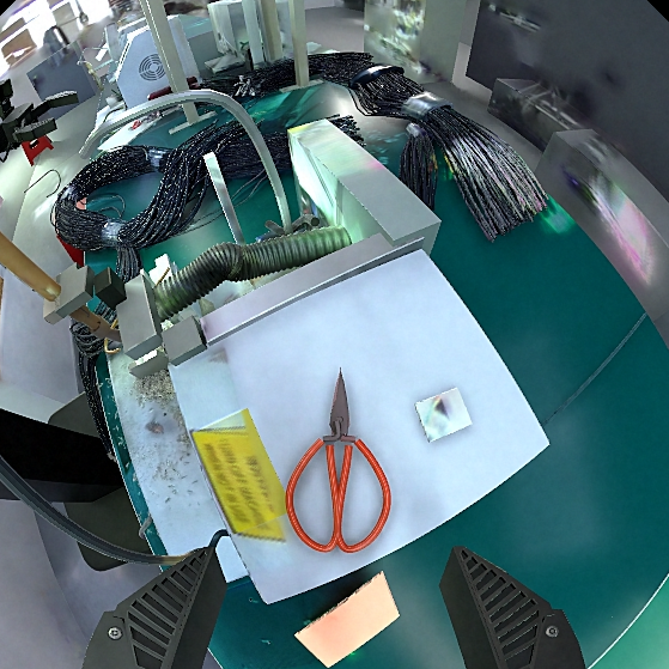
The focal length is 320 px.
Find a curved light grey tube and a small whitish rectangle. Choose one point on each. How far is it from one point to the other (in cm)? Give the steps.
Curved light grey tube: at (171, 99), depth ≈ 14.2 cm
Small whitish rectangle: at (441, 418), depth ≈ 20.5 cm
Gap in the image plane ≈ 26.5 cm
Depth gap = 20.5 - 14.2 = 6.3 cm
Total distance = √(gap in the image plane² + depth gap²) = √(26.5² + 6.3²) = 27.2 cm
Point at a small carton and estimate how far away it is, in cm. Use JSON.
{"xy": [362, 625], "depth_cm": 19.1}
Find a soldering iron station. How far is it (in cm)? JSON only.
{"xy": [146, 326], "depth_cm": 22.3}
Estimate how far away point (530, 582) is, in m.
0.28
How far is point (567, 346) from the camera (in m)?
0.40
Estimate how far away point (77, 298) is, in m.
0.20
